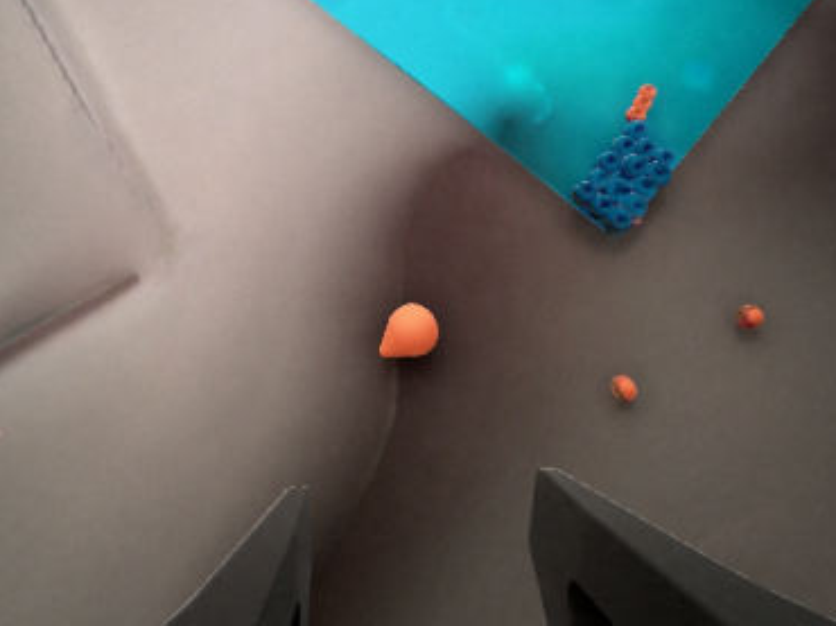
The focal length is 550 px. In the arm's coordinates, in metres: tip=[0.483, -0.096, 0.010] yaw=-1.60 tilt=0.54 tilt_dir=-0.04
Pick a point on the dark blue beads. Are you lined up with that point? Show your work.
Dark blue beads: at (631, 145)
Going straight down, the gripper lands at: (394, 465)
Offset right in the image ≈ 0.067 m
Offset up in the image ≈ 0.084 m
Image right, in the arm's axes = (cos(yaw), sin(yaw)) = (cos(-1.60), sin(-1.60)) = (-0.029, -1.000)
Image up, in the arm's axes = (-sin(yaw), cos(yaw)) = (1.000, -0.029)
Move = offset right * image right + offset up * image up = 0.067 * (-0.029, -1.000) + 0.084 * (1.000, -0.029) = (0.082, -0.069) m
Target = tip + move = (0.483, -0.096) + (0.082, -0.069) = (0.565, -0.165) m
Length of the move = sqrt(0.082^2 + (-0.069)^2) = 0.107 m
Lined up (within 0.02 m)? 0.107 >= 0.02, so no
